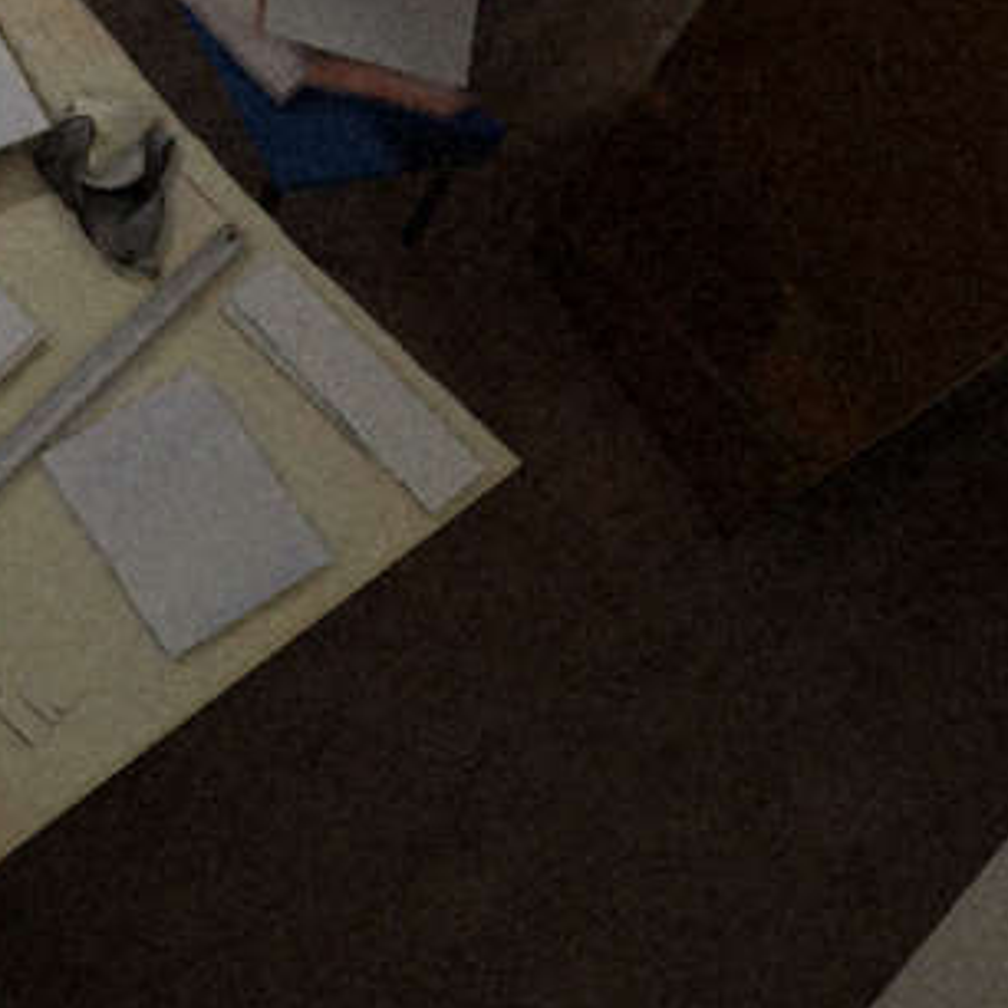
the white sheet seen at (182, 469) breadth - 0.20 m
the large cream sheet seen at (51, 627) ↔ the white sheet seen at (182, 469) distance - 0.21 m
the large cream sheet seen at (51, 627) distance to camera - 1.92 m
